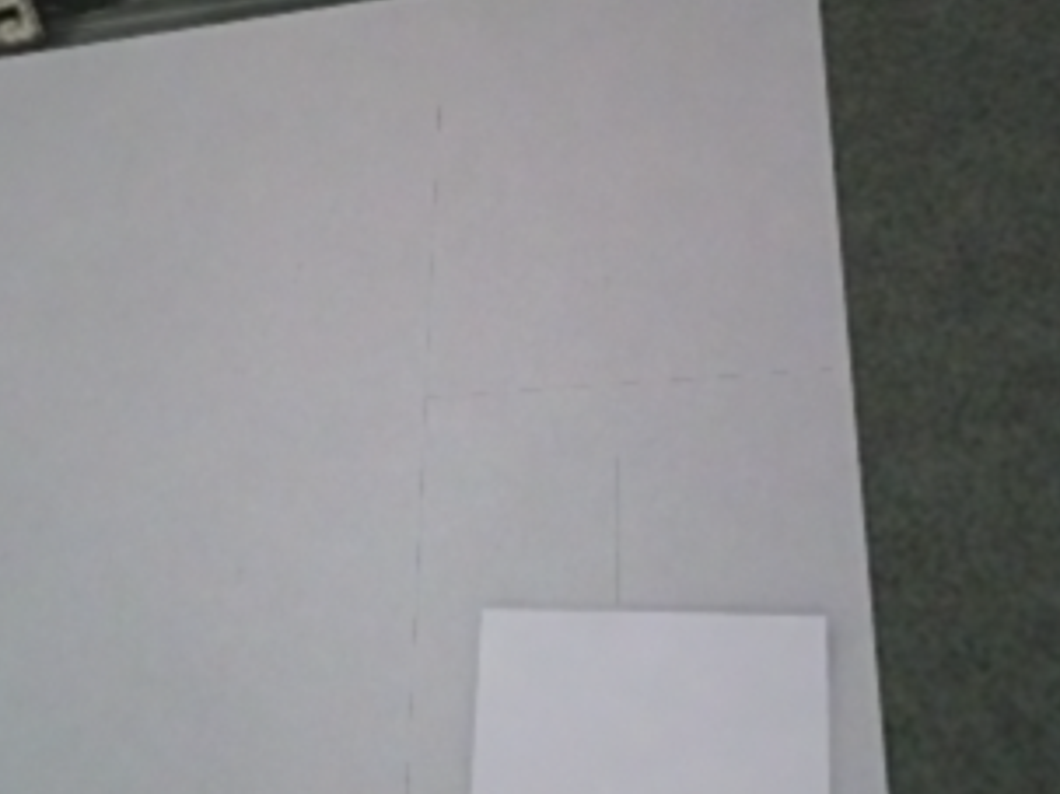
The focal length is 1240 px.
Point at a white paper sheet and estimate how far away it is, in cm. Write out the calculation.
Pixel: (652, 764)
Edges: (476, 731), (828, 736)
Size in the image = sqrt((828 - 476)^2 + (736 - 731)^2) = 352 px
Physical size ≈ 14.5 cm
Distance from the camera = focal length * physical size / size in the image = 1240 * 14.5 / 352 = 51.1 cm
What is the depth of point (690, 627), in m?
0.521
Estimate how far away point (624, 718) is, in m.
0.515
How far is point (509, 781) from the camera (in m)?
0.517
